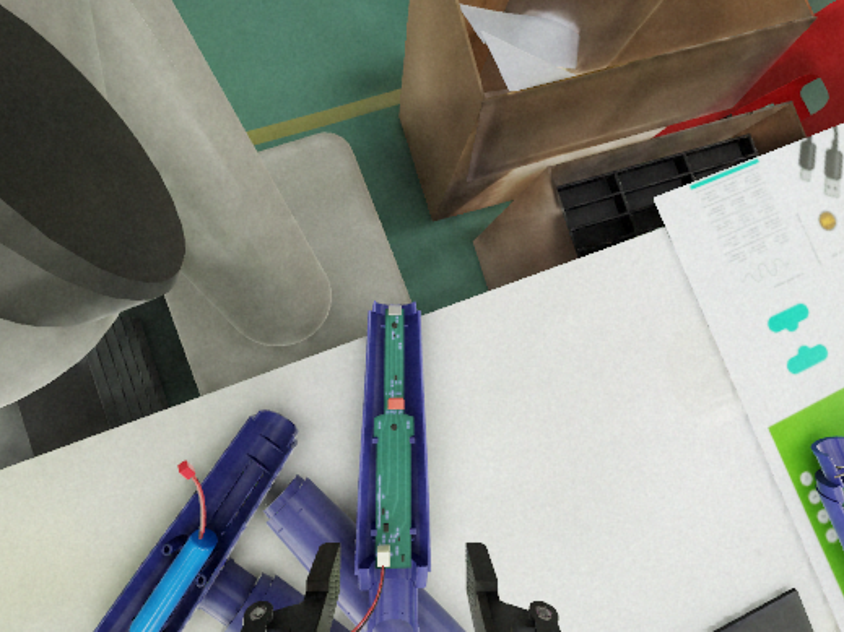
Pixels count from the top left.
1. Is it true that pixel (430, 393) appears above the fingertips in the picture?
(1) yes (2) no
1
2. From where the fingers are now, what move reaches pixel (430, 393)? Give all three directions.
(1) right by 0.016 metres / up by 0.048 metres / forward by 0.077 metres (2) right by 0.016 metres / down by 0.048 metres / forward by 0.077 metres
1
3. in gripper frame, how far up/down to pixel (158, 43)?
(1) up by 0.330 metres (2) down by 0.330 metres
1
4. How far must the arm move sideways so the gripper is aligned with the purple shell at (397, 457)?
Left by 0.004 metres
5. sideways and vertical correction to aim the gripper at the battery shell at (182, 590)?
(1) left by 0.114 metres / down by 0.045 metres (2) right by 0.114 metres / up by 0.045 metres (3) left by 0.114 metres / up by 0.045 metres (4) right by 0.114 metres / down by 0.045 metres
1
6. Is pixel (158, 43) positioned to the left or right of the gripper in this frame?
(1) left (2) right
1
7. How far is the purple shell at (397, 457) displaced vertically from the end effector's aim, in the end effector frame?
Up by 0.019 metres
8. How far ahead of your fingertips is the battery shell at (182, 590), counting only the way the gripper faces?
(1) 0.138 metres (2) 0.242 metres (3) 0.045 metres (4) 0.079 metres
3
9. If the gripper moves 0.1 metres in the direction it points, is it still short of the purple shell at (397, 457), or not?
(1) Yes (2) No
2
